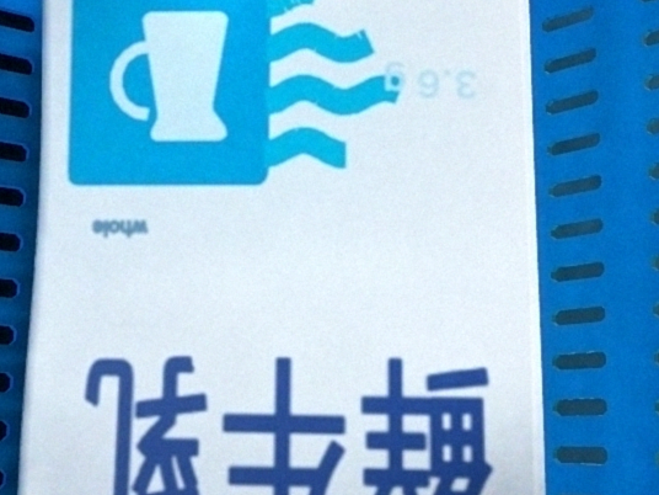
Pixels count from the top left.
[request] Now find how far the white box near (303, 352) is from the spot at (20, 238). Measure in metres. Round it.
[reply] 0.06m
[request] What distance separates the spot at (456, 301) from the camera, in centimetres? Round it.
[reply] 11cm
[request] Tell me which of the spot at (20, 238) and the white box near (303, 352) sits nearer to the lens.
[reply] the white box near (303, 352)
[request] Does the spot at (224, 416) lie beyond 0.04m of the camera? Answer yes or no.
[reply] yes
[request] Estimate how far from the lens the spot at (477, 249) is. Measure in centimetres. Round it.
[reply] 11cm
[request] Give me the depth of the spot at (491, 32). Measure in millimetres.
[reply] 116mm
